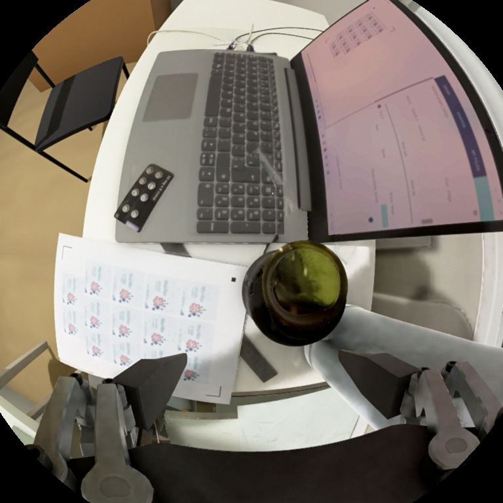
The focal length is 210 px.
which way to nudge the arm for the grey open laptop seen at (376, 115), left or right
Right.
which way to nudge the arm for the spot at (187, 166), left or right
Left.
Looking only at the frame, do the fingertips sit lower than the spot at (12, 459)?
No.
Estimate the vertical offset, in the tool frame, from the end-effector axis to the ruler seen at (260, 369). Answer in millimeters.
Down by 83 millimeters.
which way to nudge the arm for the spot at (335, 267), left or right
Right.
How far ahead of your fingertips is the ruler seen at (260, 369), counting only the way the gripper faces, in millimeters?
156 millimeters.
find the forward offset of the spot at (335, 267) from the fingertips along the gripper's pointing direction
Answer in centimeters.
4.4 centimeters.
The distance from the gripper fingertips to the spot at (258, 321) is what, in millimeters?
65 millimeters.
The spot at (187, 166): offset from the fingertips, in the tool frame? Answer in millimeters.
Left by 87 millimeters; up by 186 millimeters; forward by 93 millimeters.
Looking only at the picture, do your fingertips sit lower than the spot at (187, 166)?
Yes.
